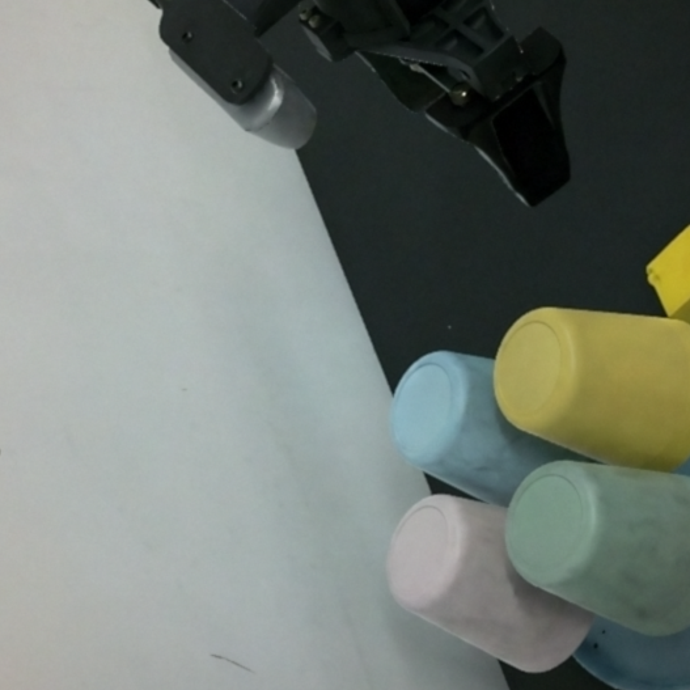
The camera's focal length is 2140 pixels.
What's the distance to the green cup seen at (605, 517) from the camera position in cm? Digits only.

92.6

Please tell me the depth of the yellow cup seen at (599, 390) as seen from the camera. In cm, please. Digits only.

95.4

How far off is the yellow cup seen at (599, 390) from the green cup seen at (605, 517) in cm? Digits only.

6.1

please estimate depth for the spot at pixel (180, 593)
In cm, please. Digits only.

103.8

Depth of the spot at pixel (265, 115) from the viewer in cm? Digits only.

76.8

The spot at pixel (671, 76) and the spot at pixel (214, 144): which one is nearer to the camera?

spot at pixel (671, 76)

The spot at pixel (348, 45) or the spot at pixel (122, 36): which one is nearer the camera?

spot at pixel (348, 45)

